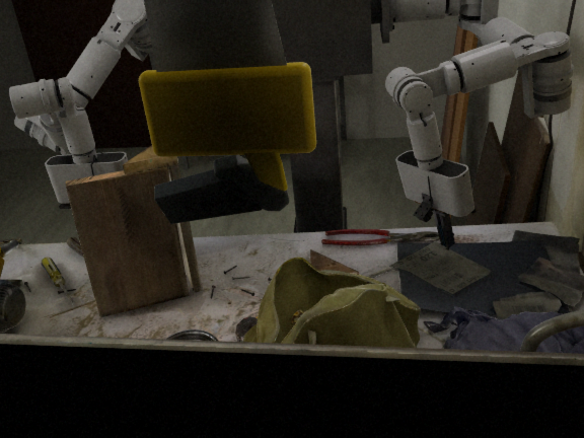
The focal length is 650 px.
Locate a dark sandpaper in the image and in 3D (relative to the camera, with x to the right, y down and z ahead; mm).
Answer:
(568, 247), at (562, 59, 1334)

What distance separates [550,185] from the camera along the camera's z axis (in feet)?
5.409

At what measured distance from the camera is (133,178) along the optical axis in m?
1.153

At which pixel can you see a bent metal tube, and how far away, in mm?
(564,324), 888 mm

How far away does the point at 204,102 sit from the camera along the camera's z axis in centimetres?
62.9

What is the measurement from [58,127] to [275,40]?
0.809 m

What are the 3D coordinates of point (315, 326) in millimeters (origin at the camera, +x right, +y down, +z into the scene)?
(34, 155, 932)

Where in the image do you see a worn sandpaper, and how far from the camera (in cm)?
[562,287], 120.1 cm

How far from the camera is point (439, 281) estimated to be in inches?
50.00

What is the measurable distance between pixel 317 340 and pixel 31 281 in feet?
2.521

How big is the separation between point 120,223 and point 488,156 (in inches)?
52.24

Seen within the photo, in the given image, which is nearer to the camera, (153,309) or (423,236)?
(153,309)

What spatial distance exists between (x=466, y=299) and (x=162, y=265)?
0.581m

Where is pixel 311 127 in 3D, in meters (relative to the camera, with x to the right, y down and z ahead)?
(0.019, -0.089, 0.630)

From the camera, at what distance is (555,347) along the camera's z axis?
1.052 meters

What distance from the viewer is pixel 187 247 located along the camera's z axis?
1.260 meters

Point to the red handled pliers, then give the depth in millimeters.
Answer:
(416, 235), 1412 millimeters

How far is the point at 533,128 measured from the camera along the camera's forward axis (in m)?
1.715

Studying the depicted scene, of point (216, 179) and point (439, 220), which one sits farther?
point (439, 220)

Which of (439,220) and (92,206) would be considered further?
(439,220)

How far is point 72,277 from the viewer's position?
1408 millimetres
